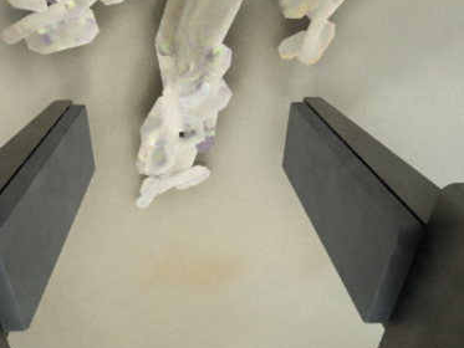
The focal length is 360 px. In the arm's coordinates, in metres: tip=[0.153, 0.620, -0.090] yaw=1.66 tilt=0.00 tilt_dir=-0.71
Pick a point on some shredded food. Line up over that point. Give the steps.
Shredded food: at (195, 90)
Spot straight below the gripper: (188, 122)
Gap right in the picture ~ 0.002 m
Gap up in the picture ~ 0.009 m
Picture right, in the arm's axes = (cos(yaw), sin(yaw)) = (cos(1.66), sin(1.66)) = (-0.089, 0.996)
Picture up, in the arm's axes = (-sin(yaw), cos(yaw)) = (-0.996, -0.089)
Move = gap right * picture right + gap up * picture up = 0.002 * (-0.089, 0.996) + 0.009 * (-0.996, -0.089) = (-0.009, 0.001) m
New position = tip + move = (0.153, 0.620) + (-0.009, 0.001) = (0.144, 0.621) m
Distance to move = sqrt((-0.009)**2 + 0.001**2) = 0.009 m
Lined up before the move (within 0.02 m)? 0.009 < 0.02, so yes
